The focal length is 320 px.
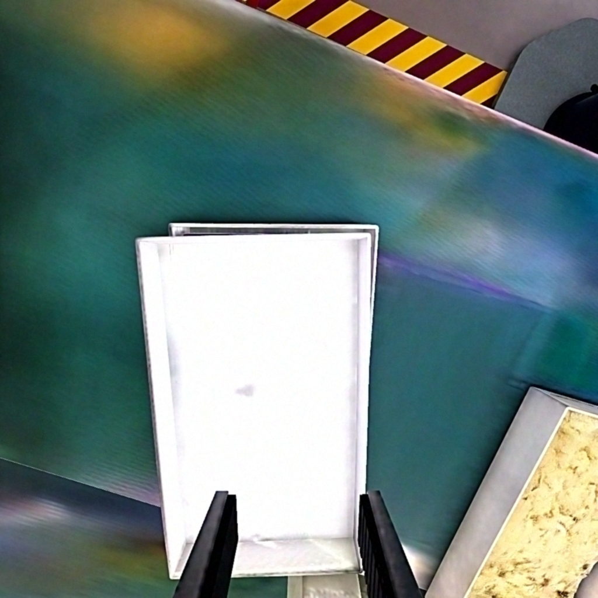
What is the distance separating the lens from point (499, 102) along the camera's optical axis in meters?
0.820

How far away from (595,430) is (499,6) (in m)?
1.059

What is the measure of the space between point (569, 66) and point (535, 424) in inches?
40.29

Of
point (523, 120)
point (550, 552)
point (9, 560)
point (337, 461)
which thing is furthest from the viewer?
point (523, 120)

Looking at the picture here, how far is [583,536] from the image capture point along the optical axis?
23.9cm

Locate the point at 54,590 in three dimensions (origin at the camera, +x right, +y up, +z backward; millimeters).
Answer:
(-212, -252, -278)

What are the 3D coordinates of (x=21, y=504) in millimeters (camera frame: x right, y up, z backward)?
(-224, -166, -260)

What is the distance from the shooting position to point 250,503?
0.695 feet

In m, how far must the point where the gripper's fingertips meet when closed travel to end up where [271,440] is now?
0.087

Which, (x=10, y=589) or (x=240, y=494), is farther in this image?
(x=10, y=589)

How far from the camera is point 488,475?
24.4 centimetres

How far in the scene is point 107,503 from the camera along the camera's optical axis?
0.259 metres

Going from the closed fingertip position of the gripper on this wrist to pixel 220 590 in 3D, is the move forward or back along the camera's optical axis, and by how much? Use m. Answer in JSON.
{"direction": "back", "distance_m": 0.027}

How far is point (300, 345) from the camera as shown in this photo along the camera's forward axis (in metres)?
0.193

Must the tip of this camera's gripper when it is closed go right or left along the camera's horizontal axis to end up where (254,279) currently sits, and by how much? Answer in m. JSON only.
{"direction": "left", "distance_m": 0.025}

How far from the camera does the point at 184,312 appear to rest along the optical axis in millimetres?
187

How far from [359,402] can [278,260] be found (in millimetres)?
96

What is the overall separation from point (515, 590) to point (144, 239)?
369 mm

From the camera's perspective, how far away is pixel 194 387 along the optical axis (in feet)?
0.643

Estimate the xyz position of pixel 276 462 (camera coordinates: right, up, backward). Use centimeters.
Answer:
(-1.4, -10.5, -20.7)

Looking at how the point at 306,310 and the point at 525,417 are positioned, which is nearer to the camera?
the point at 306,310

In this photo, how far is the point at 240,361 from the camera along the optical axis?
0.194 m

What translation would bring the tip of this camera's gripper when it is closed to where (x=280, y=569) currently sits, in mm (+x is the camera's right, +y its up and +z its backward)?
(-11, -86, -78)

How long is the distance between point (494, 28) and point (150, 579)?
4.091 ft

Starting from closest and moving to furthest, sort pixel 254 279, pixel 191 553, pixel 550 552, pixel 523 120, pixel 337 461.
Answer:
pixel 191 553 → pixel 254 279 → pixel 337 461 → pixel 550 552 → pixel 523 120

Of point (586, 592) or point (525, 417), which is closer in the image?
point (525, 417)
